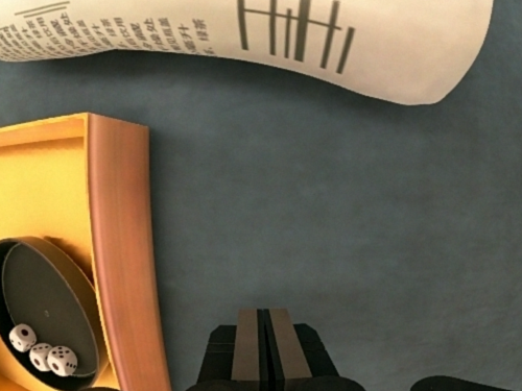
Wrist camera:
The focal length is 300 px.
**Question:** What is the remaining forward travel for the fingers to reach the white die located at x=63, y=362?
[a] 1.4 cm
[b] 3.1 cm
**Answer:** b

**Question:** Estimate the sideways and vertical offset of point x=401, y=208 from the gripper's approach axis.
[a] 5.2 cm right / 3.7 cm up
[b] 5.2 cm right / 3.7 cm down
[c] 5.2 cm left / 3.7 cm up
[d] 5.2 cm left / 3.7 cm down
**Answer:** a

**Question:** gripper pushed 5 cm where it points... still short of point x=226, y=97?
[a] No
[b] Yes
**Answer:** a

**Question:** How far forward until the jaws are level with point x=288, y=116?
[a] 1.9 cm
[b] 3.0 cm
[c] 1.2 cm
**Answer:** b

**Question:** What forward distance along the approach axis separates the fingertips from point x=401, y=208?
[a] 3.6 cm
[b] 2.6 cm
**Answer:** b

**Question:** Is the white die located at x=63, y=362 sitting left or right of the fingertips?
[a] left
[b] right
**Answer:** a

